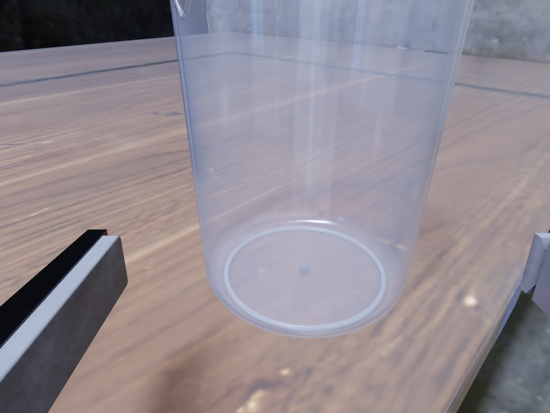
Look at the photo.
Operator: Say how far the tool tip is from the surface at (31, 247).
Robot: Estimated at 12.9 centimeters.
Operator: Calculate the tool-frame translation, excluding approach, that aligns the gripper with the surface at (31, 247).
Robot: The gripper should go 10.5 centimeters left and 3.4 centimeters down.
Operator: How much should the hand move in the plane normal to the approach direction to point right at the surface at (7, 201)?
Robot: Move 13.6 centimeters left and 2.9 centimeters down.
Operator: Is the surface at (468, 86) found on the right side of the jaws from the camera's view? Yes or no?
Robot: Yes.
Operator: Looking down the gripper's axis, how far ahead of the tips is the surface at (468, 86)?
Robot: About 35.6 centimeters, forward only.
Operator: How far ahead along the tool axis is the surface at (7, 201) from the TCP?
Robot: Roughly 10.5 centimeters.
